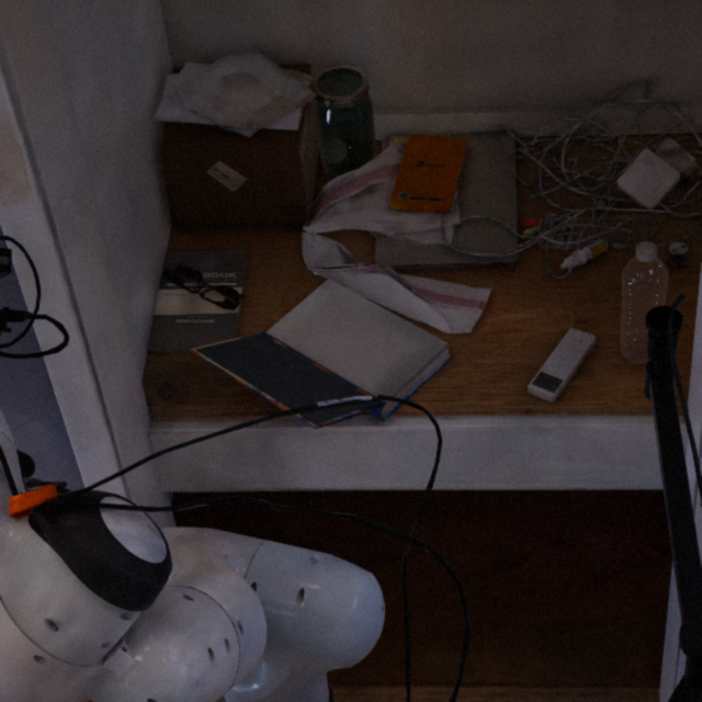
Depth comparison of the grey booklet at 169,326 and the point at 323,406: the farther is the grey booklet at 169,326.
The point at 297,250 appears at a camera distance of 2.45 m.
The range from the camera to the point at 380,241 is 2.43 m.
